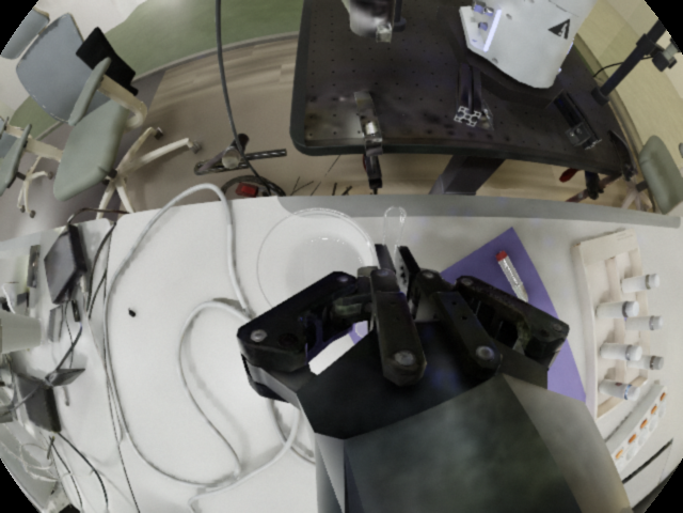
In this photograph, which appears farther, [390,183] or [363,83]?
[390,183]

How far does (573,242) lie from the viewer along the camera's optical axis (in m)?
0.31

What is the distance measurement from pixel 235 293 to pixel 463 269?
0.937 feet

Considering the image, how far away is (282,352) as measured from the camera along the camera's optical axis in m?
0.07

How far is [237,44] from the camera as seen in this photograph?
133.7cm

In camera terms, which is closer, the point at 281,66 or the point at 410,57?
the point at 410,57

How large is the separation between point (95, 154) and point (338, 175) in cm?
107.5

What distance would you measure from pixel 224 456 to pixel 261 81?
162.8cm

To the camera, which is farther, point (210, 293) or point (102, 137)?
point (102, 137)

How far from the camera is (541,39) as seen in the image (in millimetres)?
207

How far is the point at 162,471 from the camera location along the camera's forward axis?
27.2 centimetres

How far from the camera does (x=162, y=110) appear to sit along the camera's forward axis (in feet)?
4.28

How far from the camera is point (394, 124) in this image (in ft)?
1.03

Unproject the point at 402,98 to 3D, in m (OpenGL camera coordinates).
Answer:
(0.084, 0.214, -0.323)

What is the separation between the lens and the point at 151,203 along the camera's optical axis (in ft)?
3.83

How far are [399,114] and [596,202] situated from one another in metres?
1.54

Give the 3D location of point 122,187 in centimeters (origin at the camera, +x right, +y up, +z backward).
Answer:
(-108.5, 34.1, -101.8)
